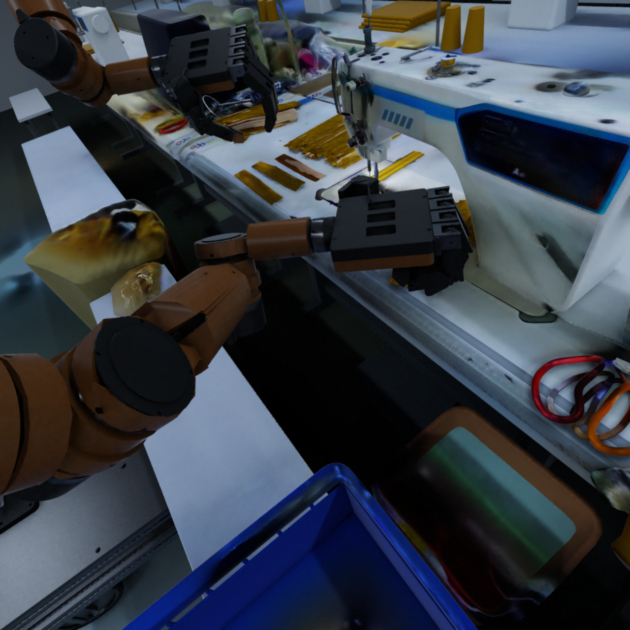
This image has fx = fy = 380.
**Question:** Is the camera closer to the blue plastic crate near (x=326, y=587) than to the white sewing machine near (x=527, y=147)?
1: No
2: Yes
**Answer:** 1

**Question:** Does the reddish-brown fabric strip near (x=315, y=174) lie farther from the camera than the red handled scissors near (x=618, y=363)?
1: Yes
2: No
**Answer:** 1

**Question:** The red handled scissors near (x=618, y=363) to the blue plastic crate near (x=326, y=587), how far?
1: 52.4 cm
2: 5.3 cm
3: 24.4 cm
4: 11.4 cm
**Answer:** 1

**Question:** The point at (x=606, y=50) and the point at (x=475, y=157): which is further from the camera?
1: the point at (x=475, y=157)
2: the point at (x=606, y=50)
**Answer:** 2

